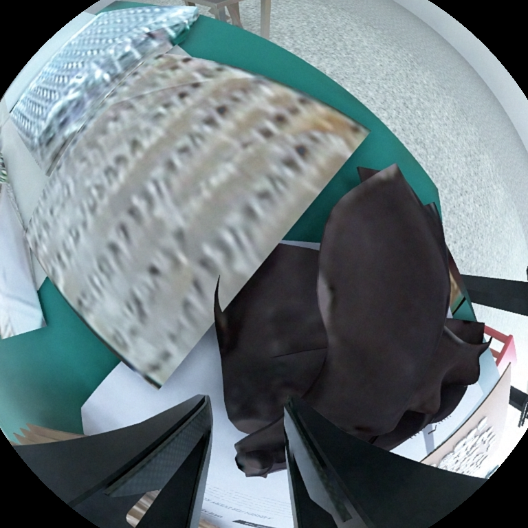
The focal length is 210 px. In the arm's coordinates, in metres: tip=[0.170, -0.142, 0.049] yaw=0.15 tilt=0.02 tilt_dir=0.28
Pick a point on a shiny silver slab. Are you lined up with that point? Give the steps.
Shiny silver slab: pixel (81, 104)
Going straight down, the gripper lands at: (253, 364)
Offset right in the image ~ -0.139 m
Offset up in the image ~ 0.181 m
Image right, in the arm's axes = (cos(yaw), sin(yaw)) = (cos(0.15), sin(0.15)) = (0.989, 0.149)
Image up, in the arm's axes = (-sin(yaw), cos(yaw)) = (-0.149, 0.989)
Move = offset right * image right + offset up * image up = -0.139 * (0.989, 0.149) + 0.181 * (-0.149, 0.989) = (-0.164, 0.158) m
Goal = tip + move = (0.170, -0.142) + (-0.164, 0.158) = (0.006, 0.016) m
Length of the move = sqrt((-0.164)**2 + 0.158**2) = 0.228 m
Lined up (within 0.02 m)? 0.228 >= 0.02, so no
